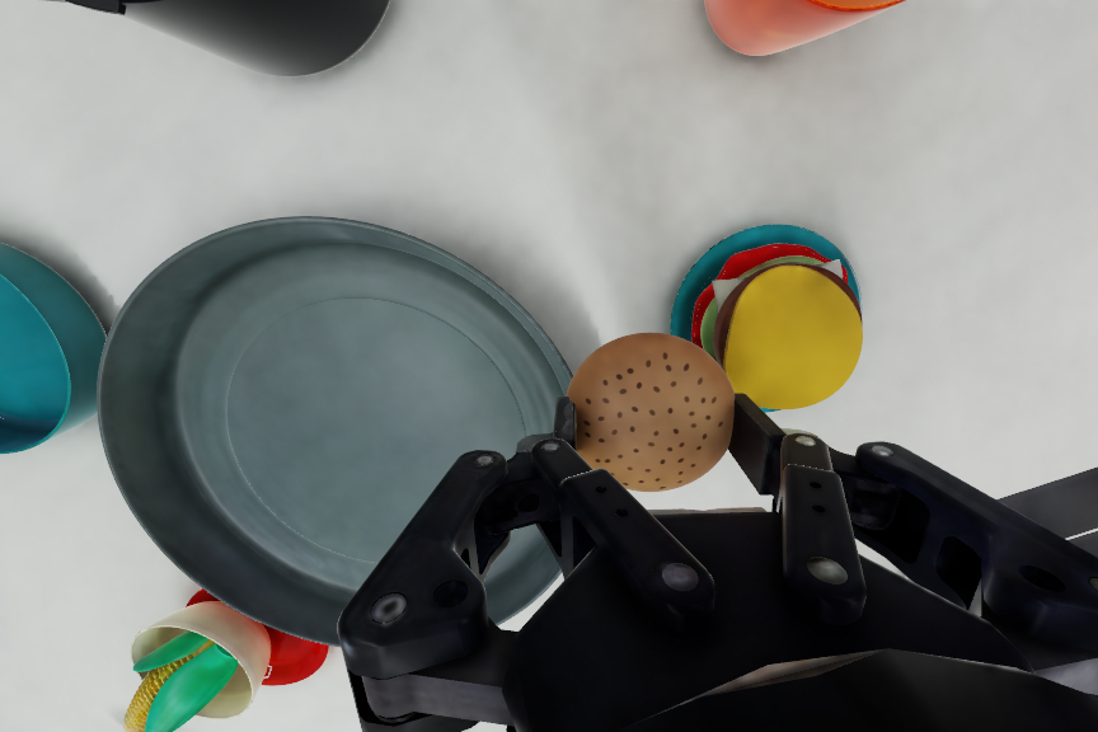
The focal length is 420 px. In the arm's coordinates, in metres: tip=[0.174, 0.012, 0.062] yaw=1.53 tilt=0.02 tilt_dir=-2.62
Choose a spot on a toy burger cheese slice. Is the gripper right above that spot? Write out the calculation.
Toy burger cheese slice: at (777, 318)
Spot straight below the gripper: (627, 359)
Error right in the picture: about 0.060 m
Error up in the picture: about 0.033 m
Picture right, in the arm's axes = (cos(yaw), sin(yaw)) = (cos(1.53), sin(1.53)) = (0.041, 0.999)
Picture up, in the arm's axes = (-sin(yaw), cos(yaw)) = (-0.999, 0.041)
Move = error right * picture right + error up * picture up = 0.060 * (0.041, 0.999) + 0.033 * (-0.999, 0.041) = (-0.031, 0.061) m
Goal = tip + move = (0.174, 0.012) + (-0.031, 0.061) = (0.143, 0.073) m
Length of the move = sqrt((-0.031)^2 + 0.061^2) = 0.068 m
Lined up (within 0.02 m)? 0.068 >= 0.02, so no
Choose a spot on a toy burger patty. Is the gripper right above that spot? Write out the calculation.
Toy burger patty: at (728, 309)
Spot straight below the gripper: (627, 359)
Error right in the picture: about 0.040 m
Error up in the picture: about 0.036 m
Picture right, in the arm's axes = (cos(yaw), sin(yaw)) = (cos(1.53), sin(1.53)) = (0.041, 0.999)
Picture up, in the arm's axes = (-sin(yaw), cos(yaw)) = (-0.999, 0.041)
Move = error right * picture right + error up * picture up = 0.040 * (0.041, 0.999) + 0.036 * (-0.999, 0.041) = (-0.034, 0.041) m
Goal = tip + move = (0.174, 0.012) + (-0.034, 0.041) = (0.140, 0.053) m
Length of the move = sqrt((-0.034)^2 + 0.041^2) = 0.053 m
Lined up (within 0.02 m)? 0.053 >= 0.02, so no
